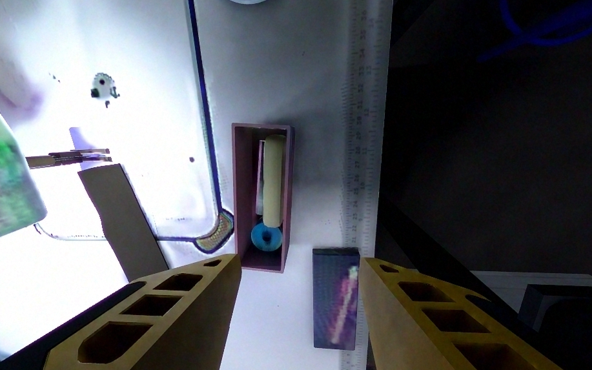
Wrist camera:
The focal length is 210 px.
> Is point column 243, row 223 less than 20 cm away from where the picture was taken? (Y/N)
Y
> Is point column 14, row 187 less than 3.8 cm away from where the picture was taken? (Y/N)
N
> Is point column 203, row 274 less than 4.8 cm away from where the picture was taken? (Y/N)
N
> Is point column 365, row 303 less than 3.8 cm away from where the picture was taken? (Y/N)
N
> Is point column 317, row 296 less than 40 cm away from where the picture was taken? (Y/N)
Y
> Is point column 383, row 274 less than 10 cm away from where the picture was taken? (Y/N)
Y
